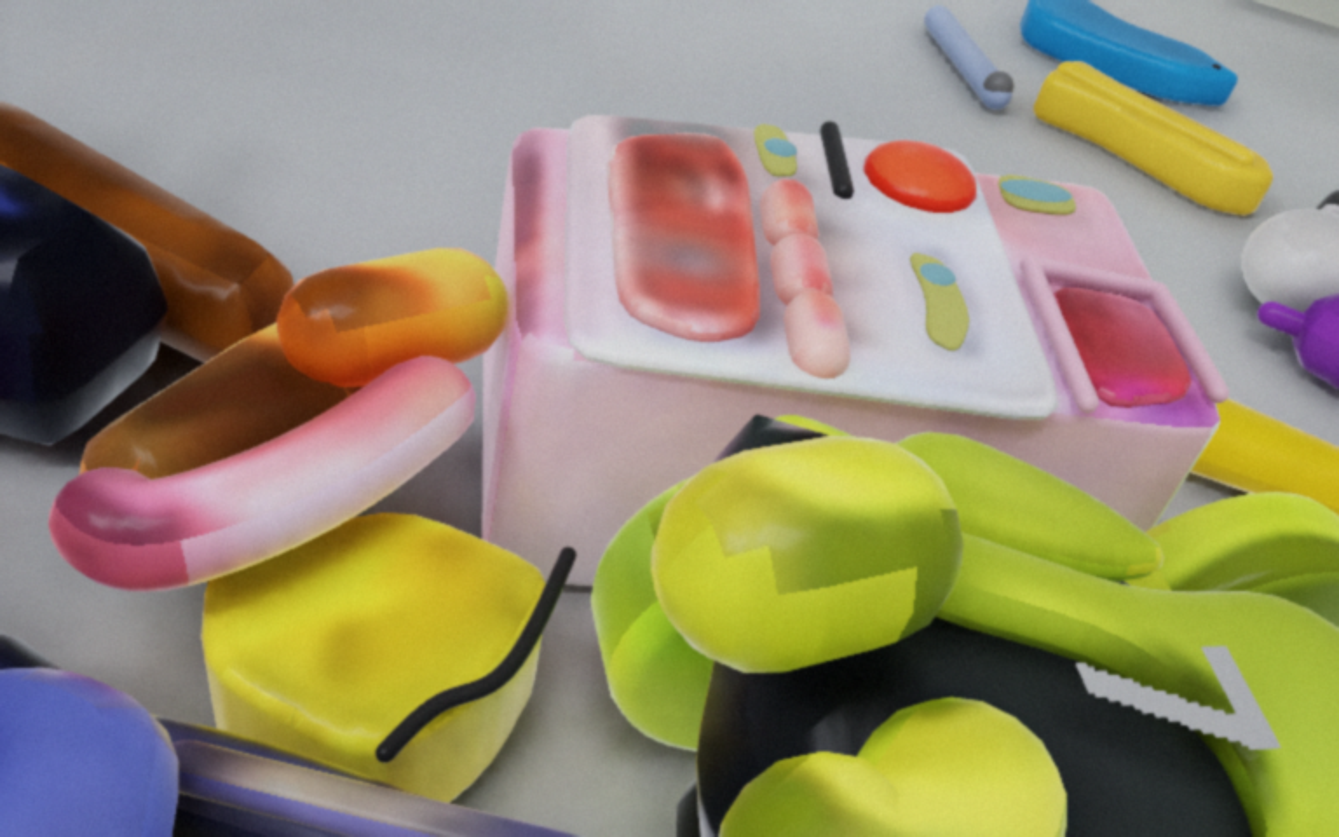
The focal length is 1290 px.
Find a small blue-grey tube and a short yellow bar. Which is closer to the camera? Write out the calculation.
Small blue-grey tube: at (945, 23), depth ≈ 40.2 cm
Short yellow bar: at (1127, 110), depth ≈ 36.5 cm
Comparison: 36.5 < 40.2
Closer to the camera: short yellow bar
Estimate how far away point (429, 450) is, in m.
0.175
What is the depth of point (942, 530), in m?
0.105
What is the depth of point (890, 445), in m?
0.109
